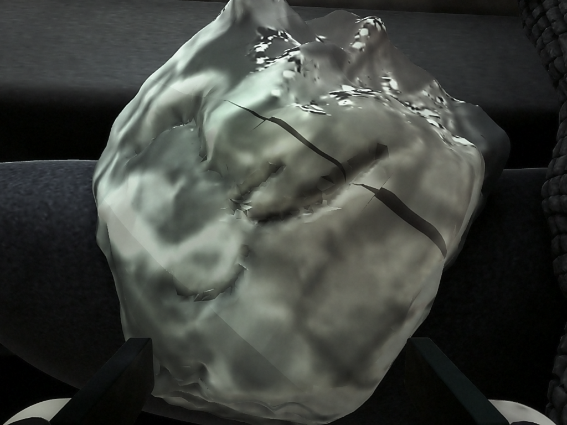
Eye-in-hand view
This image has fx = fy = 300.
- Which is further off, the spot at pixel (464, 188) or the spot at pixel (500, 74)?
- The spot at pixel (500, 74).
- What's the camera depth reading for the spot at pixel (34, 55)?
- Around 25 cm.
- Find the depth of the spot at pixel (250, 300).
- Around 13 cm.
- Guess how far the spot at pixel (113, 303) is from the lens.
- Around 19 cm.
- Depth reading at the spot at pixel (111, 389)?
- Around 8 cm.
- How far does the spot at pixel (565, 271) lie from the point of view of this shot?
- Around 17 cm.
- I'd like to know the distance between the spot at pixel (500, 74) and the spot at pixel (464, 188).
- Around 20 cm.
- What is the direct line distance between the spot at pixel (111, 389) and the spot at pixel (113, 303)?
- Around 13 cm.
